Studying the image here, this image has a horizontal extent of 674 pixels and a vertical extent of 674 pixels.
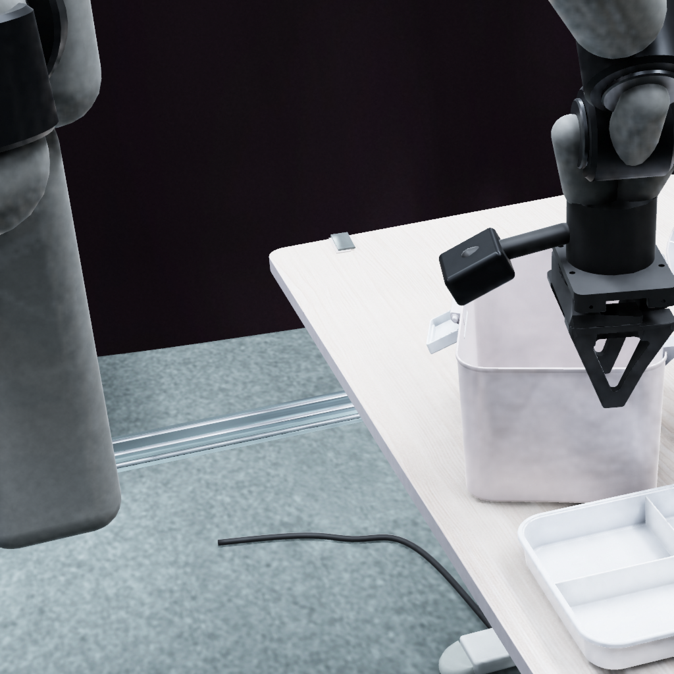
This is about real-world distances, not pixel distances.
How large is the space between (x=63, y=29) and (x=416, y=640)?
132.9 cm

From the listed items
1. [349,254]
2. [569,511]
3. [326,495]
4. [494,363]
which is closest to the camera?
[569,511]

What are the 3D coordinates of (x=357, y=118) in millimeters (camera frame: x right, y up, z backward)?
(37, 406, -2667)

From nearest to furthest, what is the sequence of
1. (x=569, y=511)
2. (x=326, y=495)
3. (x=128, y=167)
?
(x=569, y=511)
(x=326, y=495)
(x=128, y=167)

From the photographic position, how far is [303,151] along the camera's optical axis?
2.67 meters

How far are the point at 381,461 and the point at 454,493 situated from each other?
3.919 ft

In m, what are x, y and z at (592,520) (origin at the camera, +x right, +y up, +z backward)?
(0.191, -0.137, -1.074)

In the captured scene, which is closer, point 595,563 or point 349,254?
point 595,563

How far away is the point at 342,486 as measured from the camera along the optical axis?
7.477 ft

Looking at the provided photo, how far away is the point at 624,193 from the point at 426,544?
4.265ft

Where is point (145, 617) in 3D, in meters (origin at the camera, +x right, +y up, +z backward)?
(-0.269, -0.395, -2.026)

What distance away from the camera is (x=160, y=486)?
91.24 inches

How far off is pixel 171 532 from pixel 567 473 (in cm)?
119.6

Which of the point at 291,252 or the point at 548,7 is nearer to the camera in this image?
the point at 291,252

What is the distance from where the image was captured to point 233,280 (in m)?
2.73

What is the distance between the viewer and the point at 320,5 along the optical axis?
2.58m

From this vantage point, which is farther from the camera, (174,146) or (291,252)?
(174,146)

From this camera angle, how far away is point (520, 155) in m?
2.71

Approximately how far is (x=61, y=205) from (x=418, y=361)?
0.56 m

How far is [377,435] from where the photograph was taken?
124.1 cm

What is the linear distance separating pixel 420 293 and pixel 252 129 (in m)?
1.25

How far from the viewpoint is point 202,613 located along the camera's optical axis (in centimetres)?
202.4

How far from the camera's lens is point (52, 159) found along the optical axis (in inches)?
32.57
